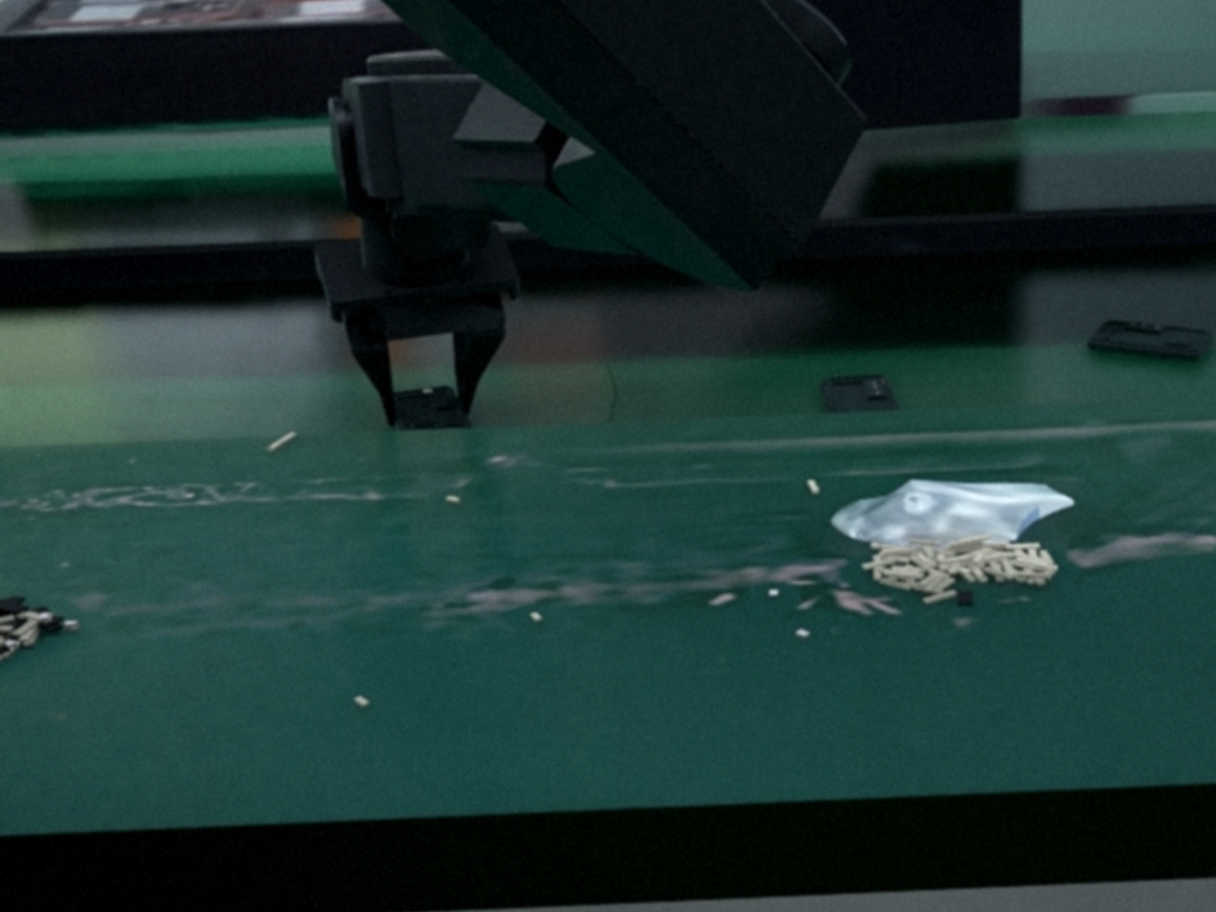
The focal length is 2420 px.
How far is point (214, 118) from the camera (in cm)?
195.5
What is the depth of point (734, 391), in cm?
140.3
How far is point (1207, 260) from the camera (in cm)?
159.2
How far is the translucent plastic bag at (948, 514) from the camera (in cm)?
120.4
